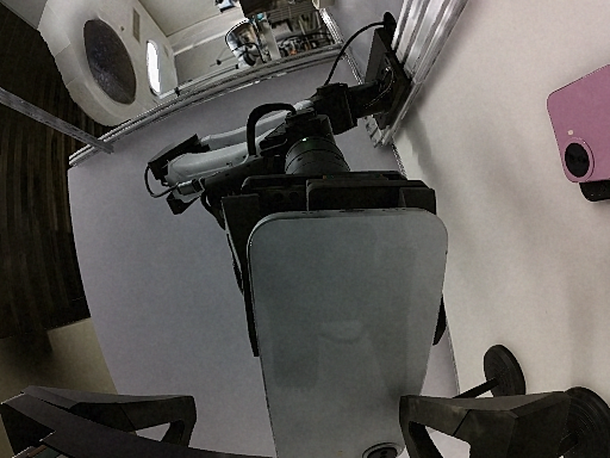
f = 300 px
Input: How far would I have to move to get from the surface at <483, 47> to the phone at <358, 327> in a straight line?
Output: Approximately 302 millimeters.
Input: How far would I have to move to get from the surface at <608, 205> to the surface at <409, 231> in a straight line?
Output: Approximately 202 millimeters.
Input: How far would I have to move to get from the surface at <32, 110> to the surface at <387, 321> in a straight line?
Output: Approximately 760 millimeters.
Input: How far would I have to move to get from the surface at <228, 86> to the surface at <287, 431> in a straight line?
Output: Approximately 771 millimeters.
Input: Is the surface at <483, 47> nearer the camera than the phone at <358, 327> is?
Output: No.
